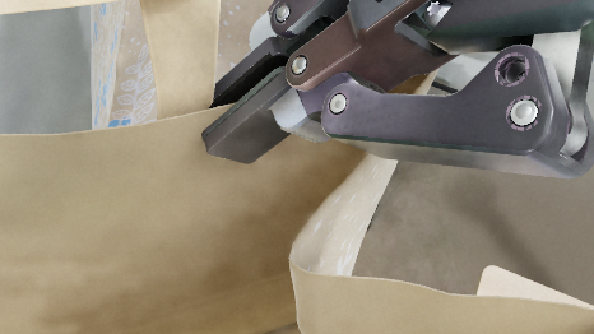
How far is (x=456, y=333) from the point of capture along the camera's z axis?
0.647 feet

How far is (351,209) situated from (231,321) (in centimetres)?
24.2

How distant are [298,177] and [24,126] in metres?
1.05

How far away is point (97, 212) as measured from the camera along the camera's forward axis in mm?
240

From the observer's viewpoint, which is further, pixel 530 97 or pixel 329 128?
pixel 329 128

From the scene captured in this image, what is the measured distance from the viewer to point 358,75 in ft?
0.59

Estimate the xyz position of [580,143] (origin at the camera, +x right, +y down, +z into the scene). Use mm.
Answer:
(60, -5, 147)

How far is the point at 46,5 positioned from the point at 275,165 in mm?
112

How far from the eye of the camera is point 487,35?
15.6 cm

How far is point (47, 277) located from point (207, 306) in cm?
12.3

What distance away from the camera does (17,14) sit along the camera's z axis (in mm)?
1046

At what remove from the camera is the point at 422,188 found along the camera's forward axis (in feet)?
6.37

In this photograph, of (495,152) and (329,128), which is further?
(329,128)

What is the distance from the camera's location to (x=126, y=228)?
0.26 meters

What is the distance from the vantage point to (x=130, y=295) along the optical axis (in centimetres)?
31.8

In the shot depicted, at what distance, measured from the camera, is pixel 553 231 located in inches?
75.21

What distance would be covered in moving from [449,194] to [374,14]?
5.989 feet

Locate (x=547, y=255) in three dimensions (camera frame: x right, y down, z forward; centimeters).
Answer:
(67.2, 23.8, 186.6)

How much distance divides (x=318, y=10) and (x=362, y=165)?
0.05m

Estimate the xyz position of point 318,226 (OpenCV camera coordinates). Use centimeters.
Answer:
(0.6, 1.8, 20.3)
